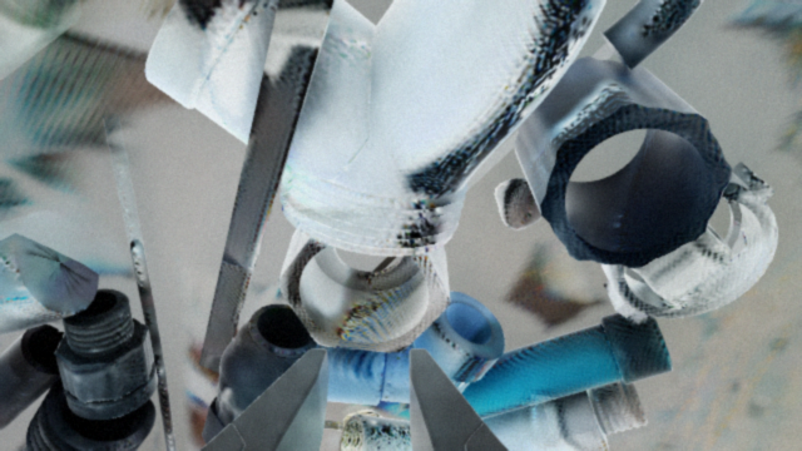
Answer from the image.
Query: Advance the TCP 0.57 inches along its approach direction: would it remain short of the small black adapter at (98, 351)? (Y/N)
Result: Y.
Query: Which way is the dark-rimmed ring fitting at (667, 212) from the fingertips, left or right, and how far, in inches?
Result: 3.0 inches right.
Query: From the hand camera, give the dark-rimmed ring fitting at (667, 212)'s vertical offset from the gripper centerline. Give it in inches.
Result: 1.0 inches up.
